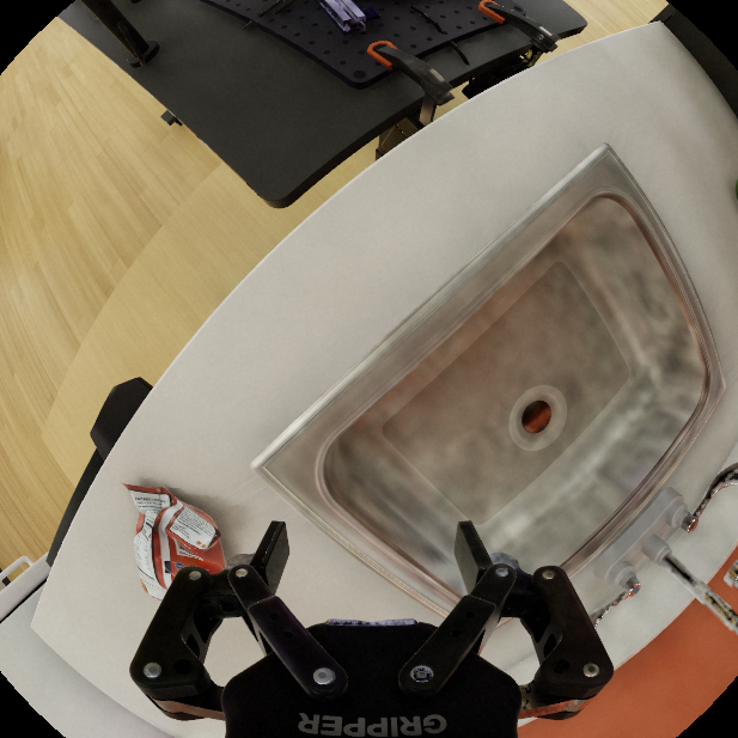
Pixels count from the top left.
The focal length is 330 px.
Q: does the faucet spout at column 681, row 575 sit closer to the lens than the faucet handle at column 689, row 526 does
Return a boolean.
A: true
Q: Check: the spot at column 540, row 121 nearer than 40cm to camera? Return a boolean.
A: true
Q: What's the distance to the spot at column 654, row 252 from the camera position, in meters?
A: 0.245m
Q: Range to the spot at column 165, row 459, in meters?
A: 0.265m
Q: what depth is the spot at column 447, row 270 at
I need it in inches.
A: 9.6in
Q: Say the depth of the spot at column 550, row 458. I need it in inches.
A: 15.3in
